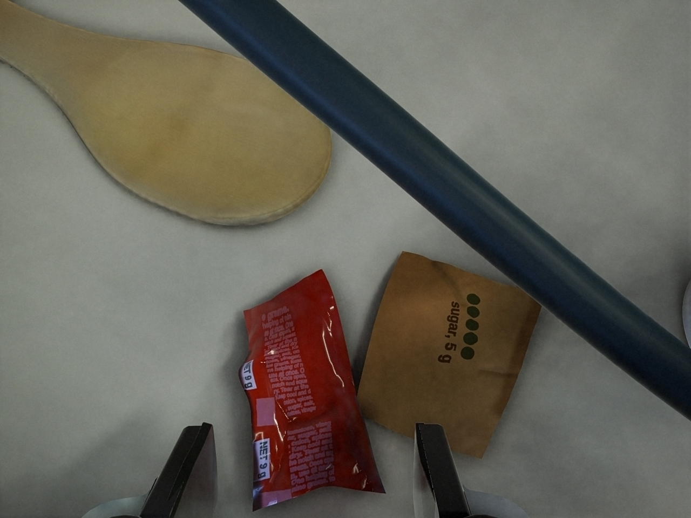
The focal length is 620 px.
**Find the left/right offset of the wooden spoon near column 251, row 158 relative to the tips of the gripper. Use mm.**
25 mm to the left

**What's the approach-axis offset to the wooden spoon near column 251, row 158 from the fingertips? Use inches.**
3.1 in

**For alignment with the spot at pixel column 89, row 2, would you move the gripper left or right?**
left

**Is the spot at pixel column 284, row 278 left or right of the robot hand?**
left

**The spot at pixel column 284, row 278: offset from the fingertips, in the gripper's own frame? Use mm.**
12 mm to the left, 32 mm up, 55 mm forward

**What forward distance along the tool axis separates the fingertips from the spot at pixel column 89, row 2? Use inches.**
4.8 in

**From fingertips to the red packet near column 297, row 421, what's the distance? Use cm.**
1.9 cm

